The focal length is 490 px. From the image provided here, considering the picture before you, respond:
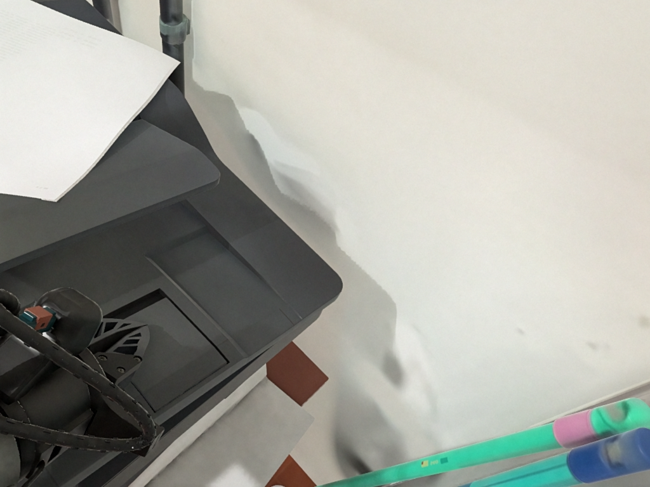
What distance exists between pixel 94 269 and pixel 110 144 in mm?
116

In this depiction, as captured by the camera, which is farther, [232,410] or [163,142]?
[232,410]

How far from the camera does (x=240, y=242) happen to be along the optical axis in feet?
1.752

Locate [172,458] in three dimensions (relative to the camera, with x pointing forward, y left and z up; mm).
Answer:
(739, 228, -322)

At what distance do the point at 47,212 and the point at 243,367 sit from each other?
0.223m

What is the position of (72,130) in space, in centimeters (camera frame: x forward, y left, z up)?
(46.3, 23.6, 10.6)

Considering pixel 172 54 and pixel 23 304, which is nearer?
pixel 23 304

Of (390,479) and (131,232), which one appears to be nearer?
(131,232)

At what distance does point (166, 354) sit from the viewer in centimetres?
41.8

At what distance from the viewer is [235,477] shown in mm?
762

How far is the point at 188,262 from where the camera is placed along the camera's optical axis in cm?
50.5

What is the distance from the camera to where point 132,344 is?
0.376 m

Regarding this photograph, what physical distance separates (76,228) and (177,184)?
9.6 cm

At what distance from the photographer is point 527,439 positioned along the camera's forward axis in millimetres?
459

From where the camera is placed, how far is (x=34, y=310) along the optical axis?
0.837 feet

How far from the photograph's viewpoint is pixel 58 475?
34.1 cm

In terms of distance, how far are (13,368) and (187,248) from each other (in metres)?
0.268
